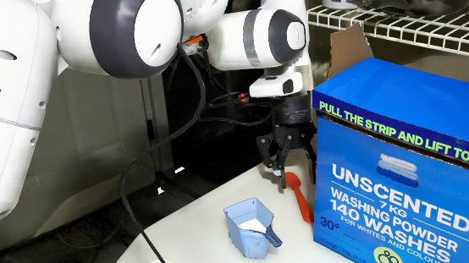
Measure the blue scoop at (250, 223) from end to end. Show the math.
Physical size ≈ 10.5 cm
Endpoints: (243, 200), (262, 258)
Size in pixels = sqrt((262 - 243)^2 + (258 - 200)^2) = 61 px
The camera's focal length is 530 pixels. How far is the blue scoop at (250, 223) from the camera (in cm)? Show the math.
Distance from the camera = focal length * physical size / size in pixels = 530 * 10.5 / 61 = 91.2 cm
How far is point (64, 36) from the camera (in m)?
0.49
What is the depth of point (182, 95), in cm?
244.2
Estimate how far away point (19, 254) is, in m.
2.28
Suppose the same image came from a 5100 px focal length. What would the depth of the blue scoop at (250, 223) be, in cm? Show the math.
Distance from the camera = focal length * physical size / size in pixels = 5100 * 10.5 / 61 = 877.9 cm
